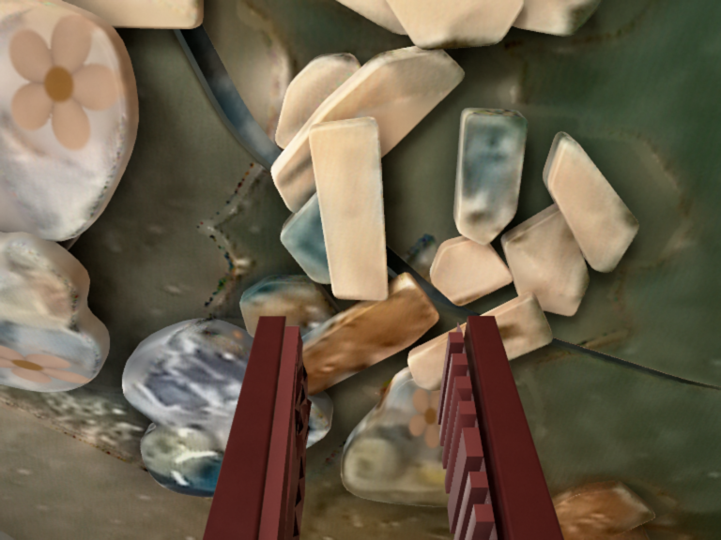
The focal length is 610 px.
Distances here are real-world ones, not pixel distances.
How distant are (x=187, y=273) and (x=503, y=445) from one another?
9.1 cm

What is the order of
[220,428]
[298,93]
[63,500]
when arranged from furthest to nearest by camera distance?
[63,500] > [220,428] > [298,93]

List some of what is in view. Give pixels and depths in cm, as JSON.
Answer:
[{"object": "cream rectangular slab", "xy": [345, 166], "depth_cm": 11.6}]

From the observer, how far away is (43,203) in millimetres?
117

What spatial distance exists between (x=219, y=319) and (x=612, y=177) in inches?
3.71

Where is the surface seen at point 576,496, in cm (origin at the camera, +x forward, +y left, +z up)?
(16.7, -5.9, -6.2)

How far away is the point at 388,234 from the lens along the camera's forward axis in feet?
0.444

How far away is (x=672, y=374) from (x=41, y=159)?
0.150m

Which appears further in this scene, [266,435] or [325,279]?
[325,279]

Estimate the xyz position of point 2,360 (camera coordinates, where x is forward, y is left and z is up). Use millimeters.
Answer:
(140, 82, -21)

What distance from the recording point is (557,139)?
0.123 metres

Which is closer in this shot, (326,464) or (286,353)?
(286,353)

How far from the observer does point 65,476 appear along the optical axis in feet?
0.557

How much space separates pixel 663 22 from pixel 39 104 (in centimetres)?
11.6

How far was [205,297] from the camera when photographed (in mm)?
143

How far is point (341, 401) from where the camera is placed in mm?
157

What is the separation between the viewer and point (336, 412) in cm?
15.9

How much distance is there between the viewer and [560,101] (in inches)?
4.80
